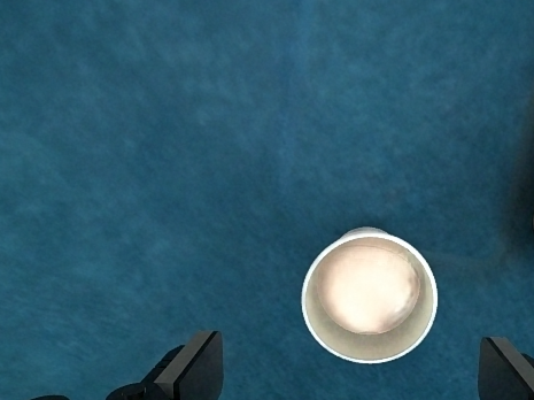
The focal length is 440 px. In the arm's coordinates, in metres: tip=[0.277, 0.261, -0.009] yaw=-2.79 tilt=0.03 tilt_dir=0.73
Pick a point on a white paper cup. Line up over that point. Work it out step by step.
White paper cup: pixel (338, 343)
Spot straight below the gripper: (353, 279)
Offset right in the picture ≈ -0.008 m
Offset up in the picture ≈ -0.039 m
Picture right, in the arm's axes = (cos(yaw), sin(yaw)) = (cos(-2.79), sin(-2.79)) = (-0.939, -0.344)
Picture up, in the arm's axes = (-sin(yaw), cos(yaw)) = (0.344, -0.939)
Move = offset right * picture right + offset up * picture up = -0.008 * (-0.939, -0.344) + (-0.039) * (0.344, -0.939) = (-0.006, 0.039) m
New position = tip + move = (0.277, 0.261) + (-0.006, 0.039) = (0.271, 0.300) m
Length of the move = sqrt((-0.006)^2 + 0.039^2) = 0.039 m
Already lined up (within 0.02 m)? 0.039 >= 0.02, so no
